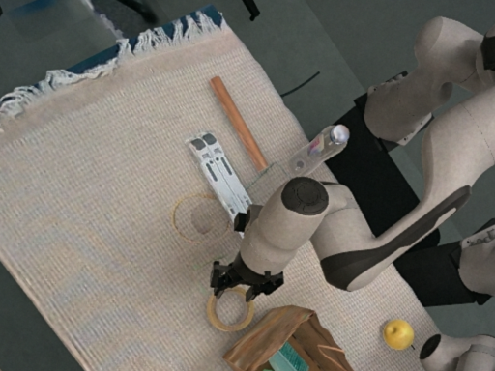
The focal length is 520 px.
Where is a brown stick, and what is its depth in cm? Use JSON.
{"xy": [248, 146], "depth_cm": 126.1}
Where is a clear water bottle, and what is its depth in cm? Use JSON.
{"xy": [298, 163], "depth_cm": 127.0}
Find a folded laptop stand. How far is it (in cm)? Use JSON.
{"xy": [241, 202], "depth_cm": 123.9}
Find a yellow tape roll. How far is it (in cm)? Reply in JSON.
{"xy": [247, 306], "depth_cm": 118.9}
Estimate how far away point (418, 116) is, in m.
1.313
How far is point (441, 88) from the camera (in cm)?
121.8
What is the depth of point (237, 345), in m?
1.143
